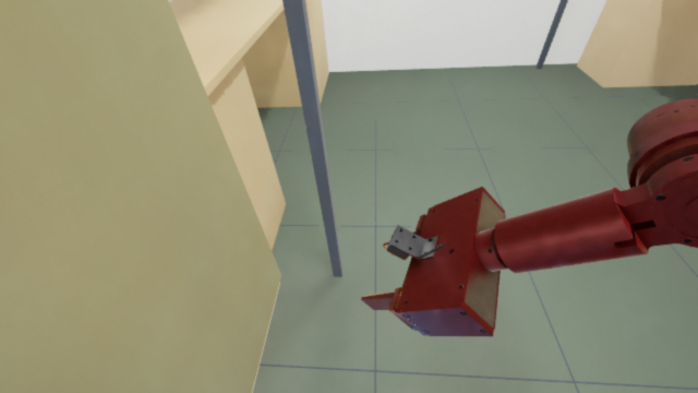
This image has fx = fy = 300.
Q: Under 800 mm from the camera, the spot at x=368, y=296? True or false?
A: true
Q: Check whether the distance from the camera to the spot at x=524, y=235 is below 120 mm. True or false?
A: false
Q: Estimate depth: the spot at x=693, y=115. Use a full sentence.
A: Along the camera's viewing axis, the spot at x=693, y=115 is 200 mm out.
Q: How far does the spot at x=454, y=300 lie from the point of view of this shot? Use a full sentence.
A: The range from the camera to the spot at x=454, y=300 is 238 mm.
Q: Which has the lower depth value, the spot at x=630, y=178 or the spot at x=697, y=223? Use a full sentence.
A: Comparing the spot at x=630, y=178 and the spot at x=697, y=223, the smaller distance from the camera belongs to the spot at x=697, y=223.
Q: Can you tell how far the spot at x=578, y=201 is from the camera? Use a full sentence.
A: The z-distance from the camera to the spot at x=578, y=201 is 214 mm.
